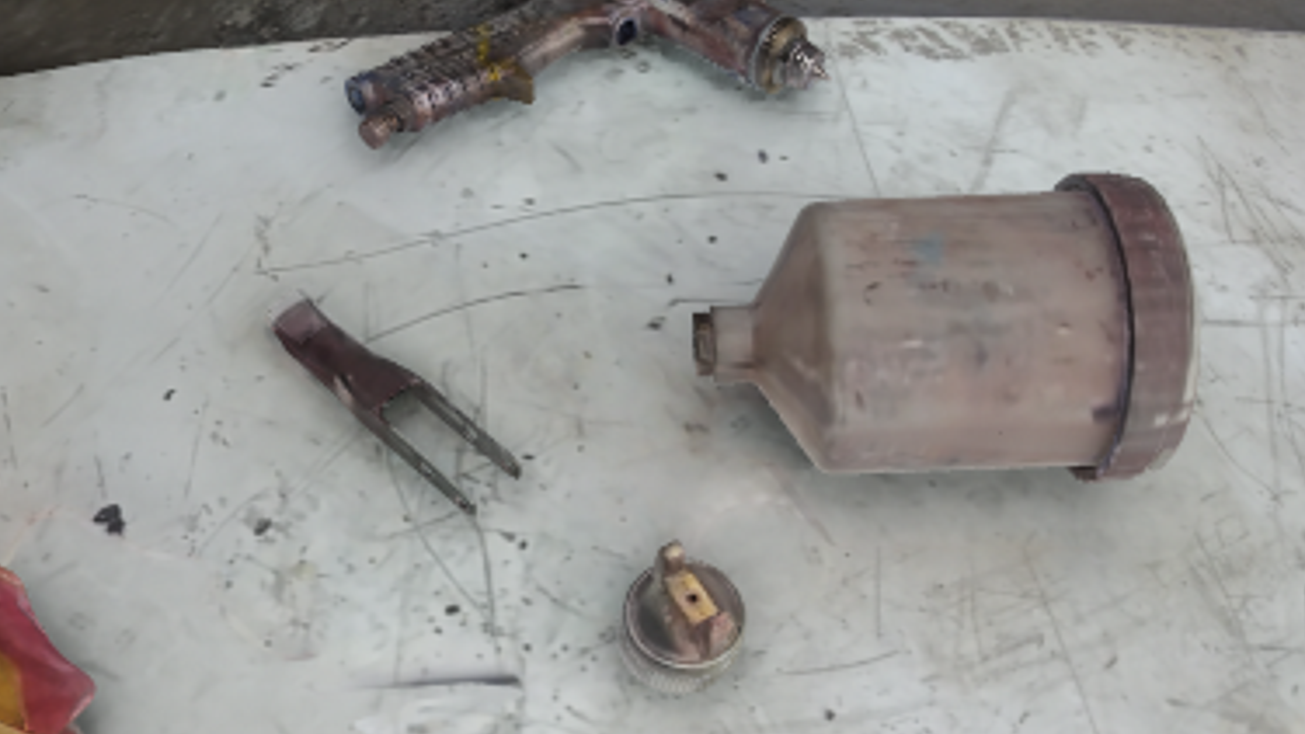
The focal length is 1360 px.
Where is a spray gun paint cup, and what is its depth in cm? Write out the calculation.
Position in the image: (937, 373)
Endpoints: (905, 198), (915, 469)
Apparent size = sqrt((915 - 905)^2 + (469 - 198)^2) = 271 px
Physical size ≈ 7.9 cm
Depth = focal length * physical size / apparent size = 1360 * 7.9 / 271 = 39.6 cm
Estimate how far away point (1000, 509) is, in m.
0.416
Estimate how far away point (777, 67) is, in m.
0.506
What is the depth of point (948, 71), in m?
0.537
